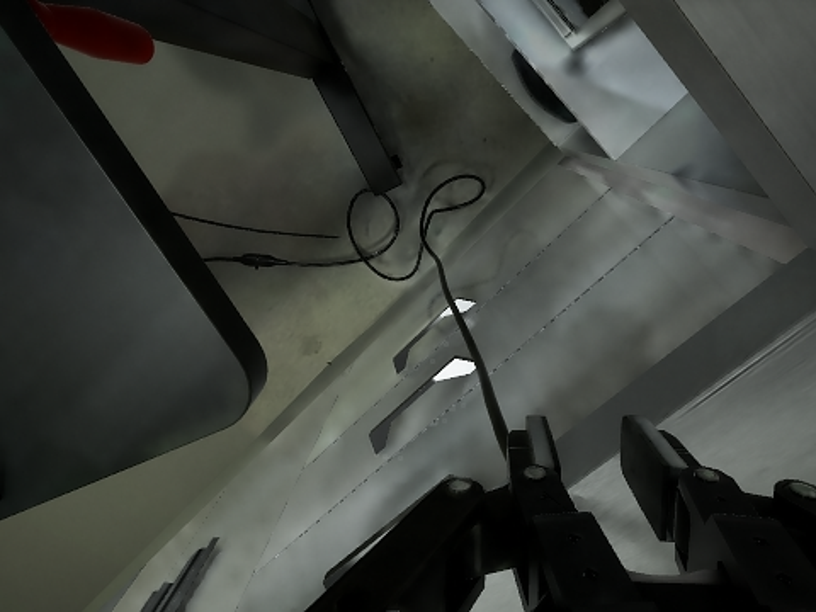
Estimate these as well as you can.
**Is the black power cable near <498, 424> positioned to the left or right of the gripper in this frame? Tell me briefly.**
Left!

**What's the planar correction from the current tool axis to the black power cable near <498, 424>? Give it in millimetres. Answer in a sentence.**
Move the gripper 24 mm to the left and 47 mm down.

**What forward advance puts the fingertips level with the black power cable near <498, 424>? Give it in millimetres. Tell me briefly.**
Estimated 115 mm.

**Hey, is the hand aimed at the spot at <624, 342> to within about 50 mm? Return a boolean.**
False

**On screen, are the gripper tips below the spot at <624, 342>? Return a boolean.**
True.

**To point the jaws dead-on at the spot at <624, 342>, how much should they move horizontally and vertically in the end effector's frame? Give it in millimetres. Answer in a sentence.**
In the tool frame, pointing the fingers straight at the spot at <624, 342> calls for a shift of 66 mm to the right and 11 mm down.

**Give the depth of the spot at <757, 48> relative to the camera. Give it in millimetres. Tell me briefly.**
About 163 mm from the camera.

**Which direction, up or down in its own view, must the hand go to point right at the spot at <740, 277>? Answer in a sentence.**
I'd say up.

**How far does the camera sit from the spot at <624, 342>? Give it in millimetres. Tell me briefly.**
Looks like 332 mm.

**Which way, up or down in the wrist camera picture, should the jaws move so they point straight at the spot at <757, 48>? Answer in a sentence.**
Move the hand up.

